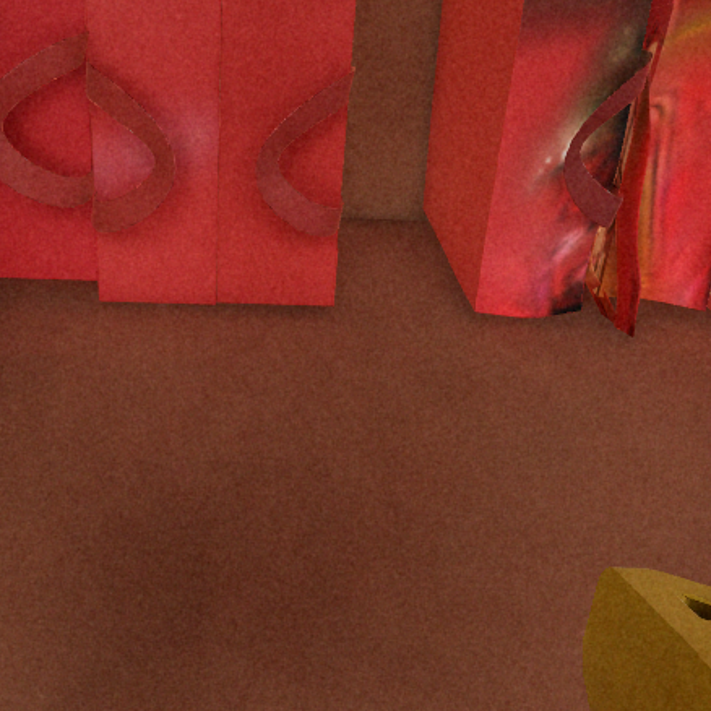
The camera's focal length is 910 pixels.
Figure out whether pixel (283, 28) or pixel (604, 580) is nearer the camera.
It's pixel (604, 580).

what's the real distance the red gift box at (8, 28) to pixel (604, 580)
(Unit: meters)
Looks like 0.362 m.

whats closer to the camera pixel (143, 328) or pixel (336, 455)
Closer: pixel (336, 455)

Estimate how far from the lens the red gift box at (8, 28) is. (Unit: meters)
The red gift box at (8, 28) sits about 0.372 m away.

From where this photo was taken, how far away is pixel (129, 588)? (Unit: meters)
It's about 0.272 m away.

Distance of pixel (239, 361) from camera < 0.3 m? (yes/no)
no

